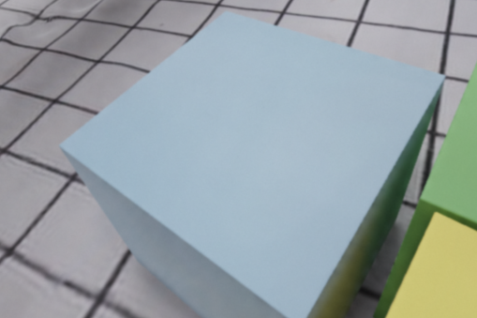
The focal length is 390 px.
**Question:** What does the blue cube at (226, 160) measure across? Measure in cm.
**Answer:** 8.6cm

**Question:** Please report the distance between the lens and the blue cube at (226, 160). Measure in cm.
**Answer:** 8.7cm

